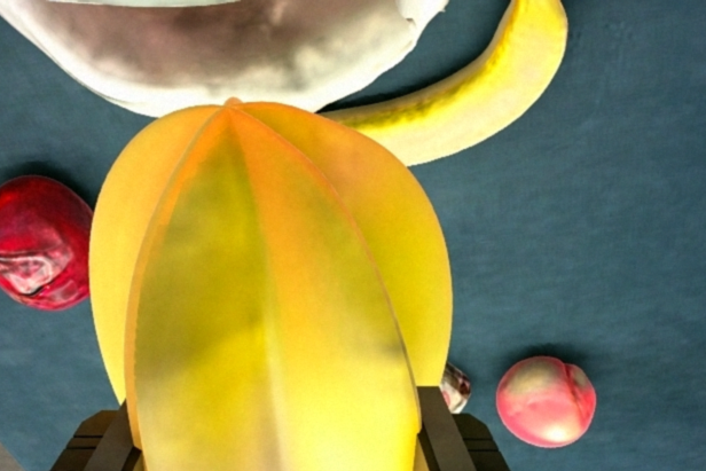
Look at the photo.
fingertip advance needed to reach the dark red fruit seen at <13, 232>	36.0 centimeters
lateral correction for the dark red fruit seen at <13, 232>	left
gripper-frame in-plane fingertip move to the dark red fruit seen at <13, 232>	left 16.6 centimeters, then down 2.8 centimeters
